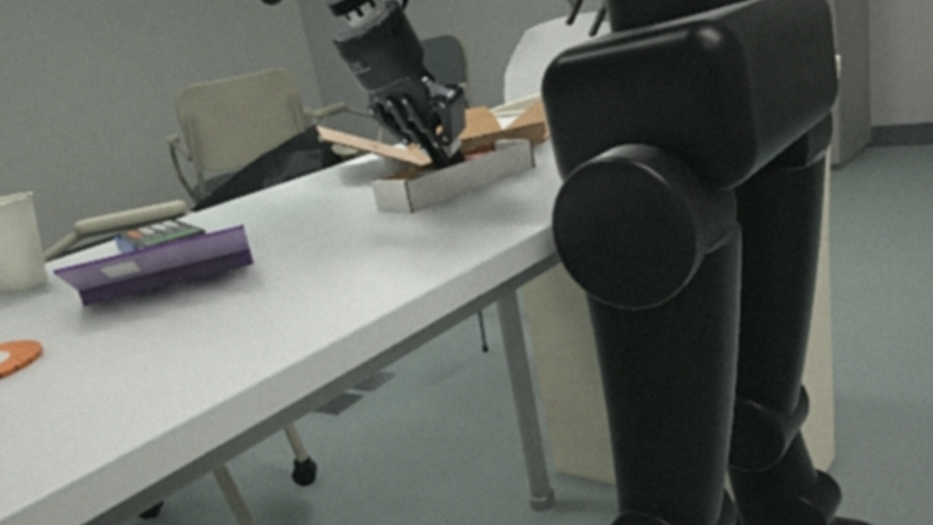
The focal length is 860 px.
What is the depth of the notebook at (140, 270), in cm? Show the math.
True span ≈ 14.9 cm
Edges: (73, 287), (248, 245)
Apparent span = √((248 − 73)² + (287 − 245)²) = 180 px
Distance from the camera = focal length × true span / apparent span = 860 × 14.9 / 180 = 71.2 cm
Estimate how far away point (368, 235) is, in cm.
81.0
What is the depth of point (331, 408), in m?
2.345
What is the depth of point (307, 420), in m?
2.312
